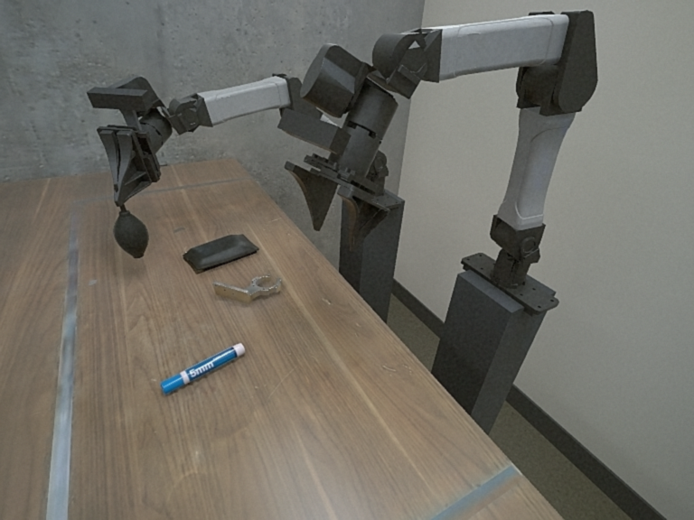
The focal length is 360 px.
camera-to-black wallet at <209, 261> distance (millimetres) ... 726
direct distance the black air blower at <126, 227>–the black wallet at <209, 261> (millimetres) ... 159
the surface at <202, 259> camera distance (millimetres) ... 724
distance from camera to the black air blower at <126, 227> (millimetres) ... 625
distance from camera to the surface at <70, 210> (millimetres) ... 915
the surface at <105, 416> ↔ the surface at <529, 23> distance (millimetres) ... 733
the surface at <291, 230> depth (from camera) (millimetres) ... 886
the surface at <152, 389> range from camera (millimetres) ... 489
